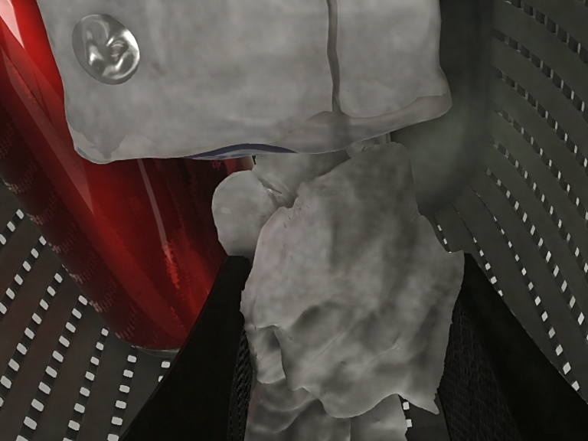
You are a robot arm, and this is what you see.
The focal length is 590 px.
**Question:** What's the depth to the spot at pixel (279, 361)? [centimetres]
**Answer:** About 11.0 cm from the camera.

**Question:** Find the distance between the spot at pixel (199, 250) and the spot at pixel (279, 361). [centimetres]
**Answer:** The distance is about 4.0 cm.

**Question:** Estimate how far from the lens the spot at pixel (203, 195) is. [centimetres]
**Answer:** I'd estimate 13.3 cm.

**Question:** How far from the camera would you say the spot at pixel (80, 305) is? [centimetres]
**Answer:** Estimated at 18.1 cm.

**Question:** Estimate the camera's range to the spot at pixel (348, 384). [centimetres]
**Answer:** Its depth is about 10.7 cm.

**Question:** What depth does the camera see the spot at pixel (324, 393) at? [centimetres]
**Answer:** 10.6 cm.

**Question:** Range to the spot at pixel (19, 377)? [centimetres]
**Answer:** About 15.4 cm.

